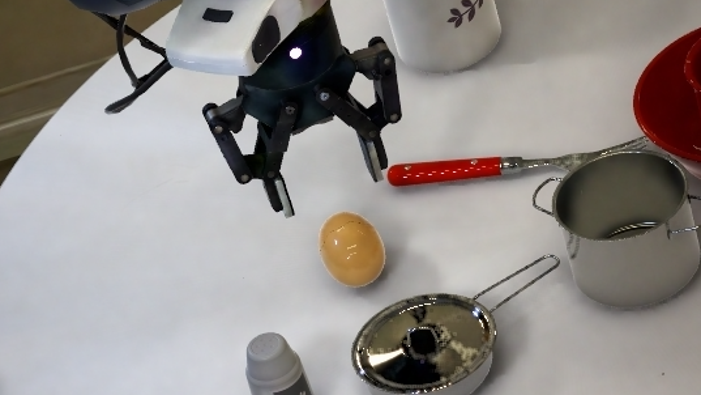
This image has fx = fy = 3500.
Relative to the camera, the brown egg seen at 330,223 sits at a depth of 8.2 ft.
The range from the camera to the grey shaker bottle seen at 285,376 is 7.7 ft.
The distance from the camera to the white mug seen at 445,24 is 8.6 ft.
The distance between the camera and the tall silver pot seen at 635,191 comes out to 8.1 ft.
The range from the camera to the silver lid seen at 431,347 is 7.8 ft.
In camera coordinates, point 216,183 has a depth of 8.6 ft.
